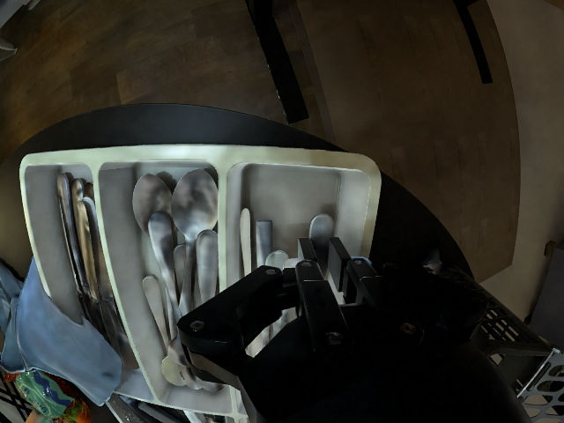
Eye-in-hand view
### nearer the camera? point (375, 11) or the spoon at (163, 243)
the spoon at (163, 243)

### Check which of point (44, 363) and point (543, 189) is farther from the camera.
point (543, 189)

### How far back from the lens is the light blue towel at (53, 346)?
approximately 154 millimetres

### How far does the knife at (84, 226) lie from the point of view of this shot?
approximately 171 millimetres

